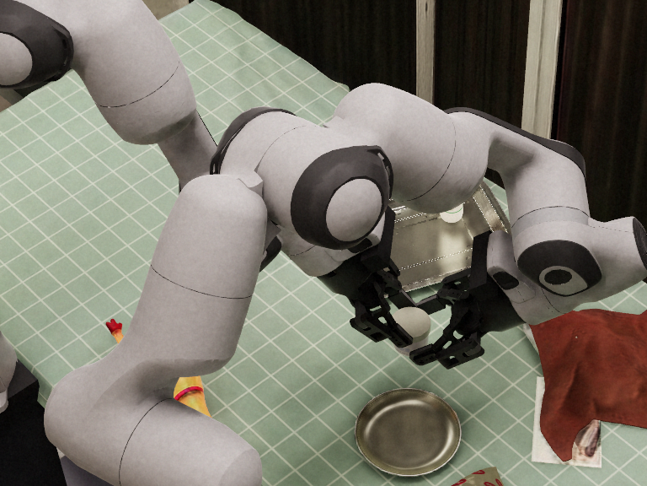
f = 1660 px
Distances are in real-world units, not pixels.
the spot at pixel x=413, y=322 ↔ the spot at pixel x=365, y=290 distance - 11 cm
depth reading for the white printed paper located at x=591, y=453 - 214 cm
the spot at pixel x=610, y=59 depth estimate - 249 cm
